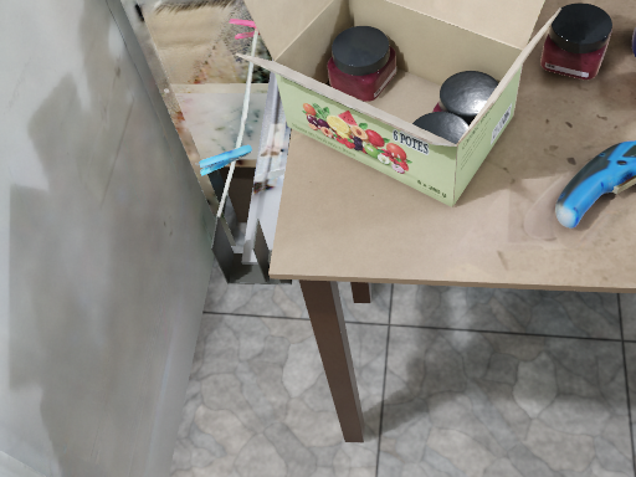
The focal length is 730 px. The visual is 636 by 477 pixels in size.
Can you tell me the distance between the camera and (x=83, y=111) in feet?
4.297

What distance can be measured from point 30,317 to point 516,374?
120.2 cm

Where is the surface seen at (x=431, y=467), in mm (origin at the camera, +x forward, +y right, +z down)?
(1746, 273, 551)

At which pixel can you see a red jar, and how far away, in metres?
(365,90), 1.082 metres

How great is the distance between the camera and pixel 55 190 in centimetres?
121.9

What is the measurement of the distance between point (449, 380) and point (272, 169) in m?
0.951

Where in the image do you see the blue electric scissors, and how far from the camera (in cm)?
(622, 165), 95.3 cm

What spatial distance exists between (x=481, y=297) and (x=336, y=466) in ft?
1.951

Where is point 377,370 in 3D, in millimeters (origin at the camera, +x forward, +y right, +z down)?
(1890, 154, 345)

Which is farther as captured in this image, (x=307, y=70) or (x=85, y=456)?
(x=85, y=456)

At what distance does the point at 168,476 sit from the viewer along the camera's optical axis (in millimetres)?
1804

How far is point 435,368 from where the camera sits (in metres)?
1.876

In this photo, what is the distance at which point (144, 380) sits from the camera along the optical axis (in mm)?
1633

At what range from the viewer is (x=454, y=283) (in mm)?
942

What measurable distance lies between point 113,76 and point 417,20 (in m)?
0.675

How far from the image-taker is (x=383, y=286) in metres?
2.018

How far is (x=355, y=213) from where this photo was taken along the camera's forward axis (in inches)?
39.69

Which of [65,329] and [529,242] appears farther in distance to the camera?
[65,329]

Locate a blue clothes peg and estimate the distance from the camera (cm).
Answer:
(236, 153), 102.7 cm

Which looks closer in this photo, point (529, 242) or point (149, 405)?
point (529, 242)
